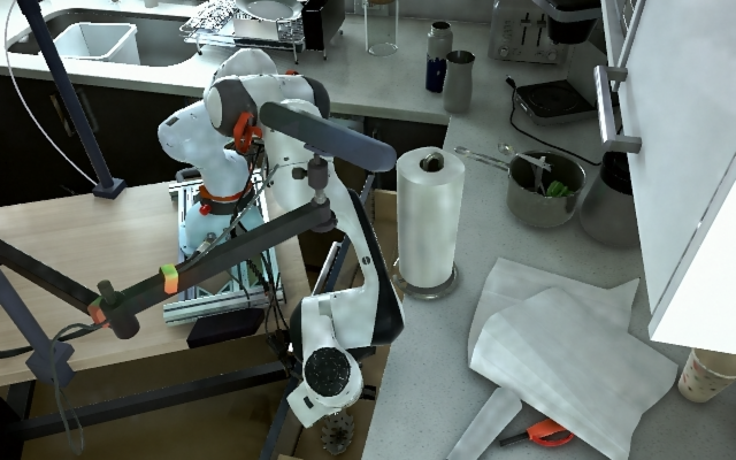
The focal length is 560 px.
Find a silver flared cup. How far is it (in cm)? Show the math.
Pixel: (458, 98)
Endpoints: (455, 113), (460, 50)
Size in pixels = √((460 − 455)² + (113 − 50)²) = 63 px
True size ≈ 17.5 cm
Distance from the camera = focal length × true size / size in pixels = 560 × 17.5 / 63 = 155.6 cm
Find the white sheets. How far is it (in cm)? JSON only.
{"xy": [570, 334], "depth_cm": 102.8}
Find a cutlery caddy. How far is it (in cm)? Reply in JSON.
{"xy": [320, 31], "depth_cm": 178.5}
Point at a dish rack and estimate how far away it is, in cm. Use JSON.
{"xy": [225, 28], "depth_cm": 199.8}
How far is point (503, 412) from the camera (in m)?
0.919
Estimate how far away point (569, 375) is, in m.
0.947
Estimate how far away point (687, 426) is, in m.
0.938
